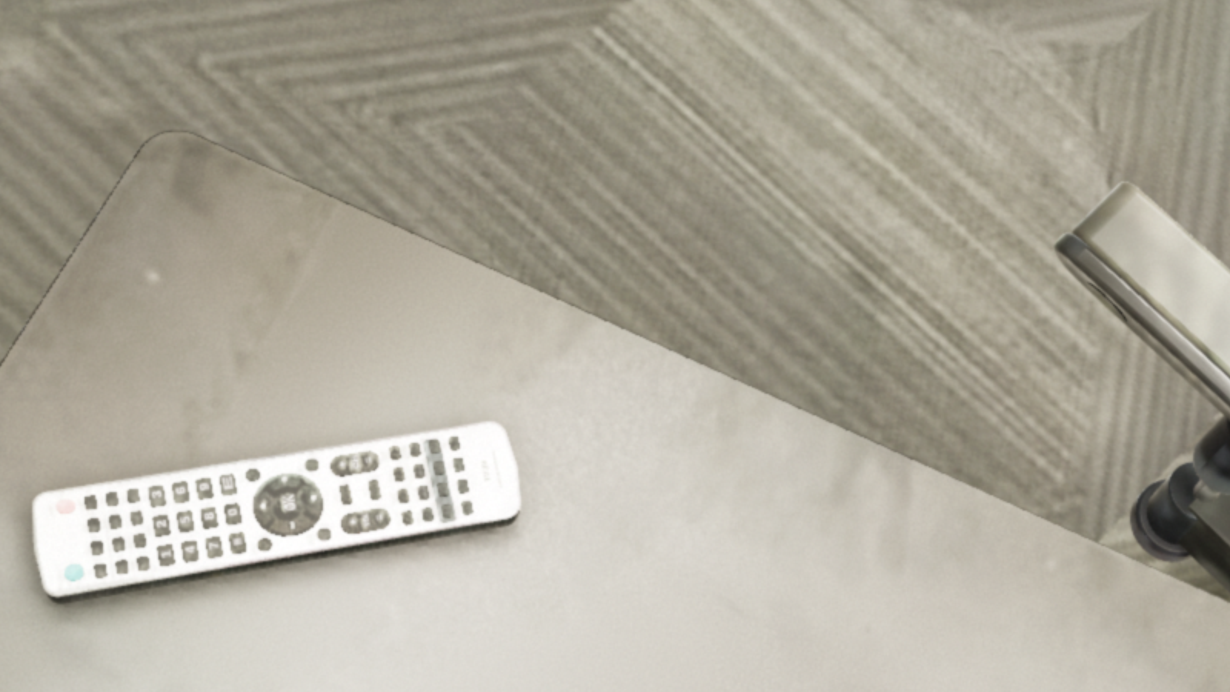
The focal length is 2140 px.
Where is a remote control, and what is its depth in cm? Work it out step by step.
Position in the image: (389, 505)
Opposite edges: (34, 551), (517, 470)
Apparent size = sqrt((517 - 34)^2 + (551 - 470)^2) = 490 px
Real size: about 20.5 cm
Distance from the camera = focal length * real size / apparent size = 2140 * 20.5 / 490 = 89.5 cm
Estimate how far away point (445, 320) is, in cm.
100.8
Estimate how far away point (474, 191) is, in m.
1.968
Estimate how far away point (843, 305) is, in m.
2.017
